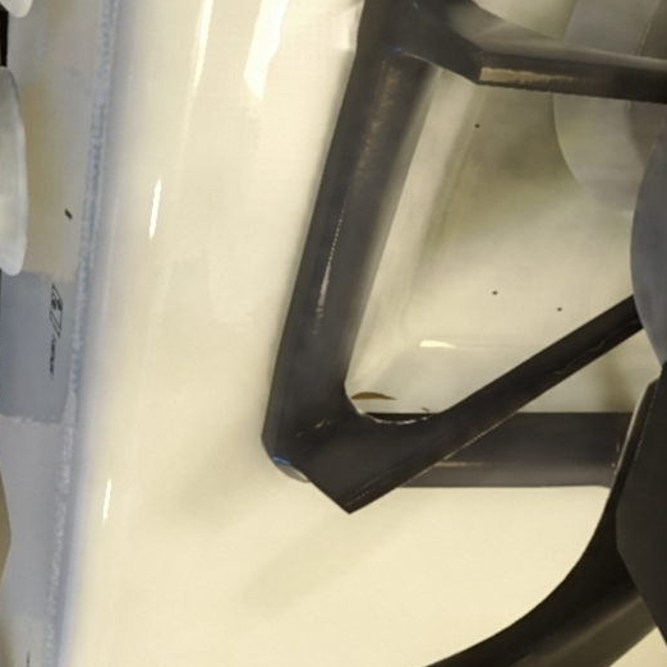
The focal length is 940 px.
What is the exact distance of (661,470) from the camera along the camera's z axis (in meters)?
0.081

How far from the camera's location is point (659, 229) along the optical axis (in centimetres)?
18.4

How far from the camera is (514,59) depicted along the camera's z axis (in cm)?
17.5

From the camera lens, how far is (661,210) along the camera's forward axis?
0.601 feet

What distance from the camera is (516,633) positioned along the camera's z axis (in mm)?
208

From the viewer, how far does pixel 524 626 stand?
20.8 cm
